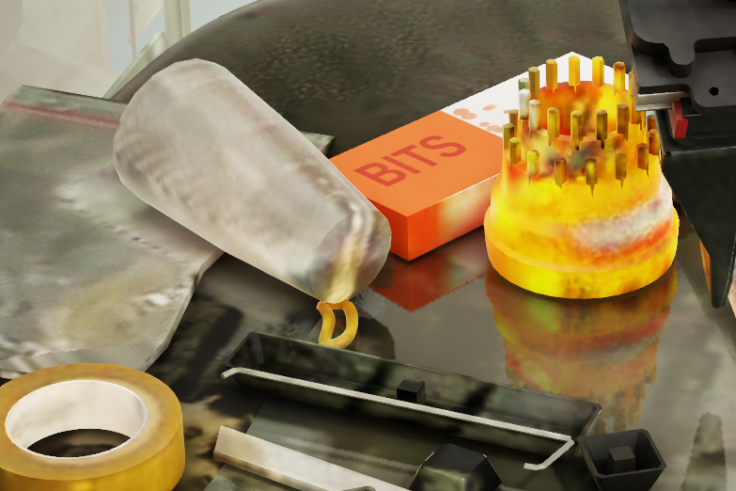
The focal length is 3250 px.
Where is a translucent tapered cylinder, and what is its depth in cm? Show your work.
Pixel: (227, 153)
Edges: (135, 92), (364, 288)
Size in the image = sqrt((364 - 135)^2 + (288 - 92)^2) = 301 px
Physical size ≈ 8.4 cm
Distance = focal length * physical size / size in the image = 3250 * 8.4 / 301 = 90.7 cm
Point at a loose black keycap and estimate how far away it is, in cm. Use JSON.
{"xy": [433, 478], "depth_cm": 78.3}
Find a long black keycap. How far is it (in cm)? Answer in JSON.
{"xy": [541, 417], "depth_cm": 81.4}
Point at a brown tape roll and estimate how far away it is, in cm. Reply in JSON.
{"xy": [34, 487], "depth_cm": 77.2}
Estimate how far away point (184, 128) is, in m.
0.865
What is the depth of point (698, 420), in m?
0.819
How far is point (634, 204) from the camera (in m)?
0.860
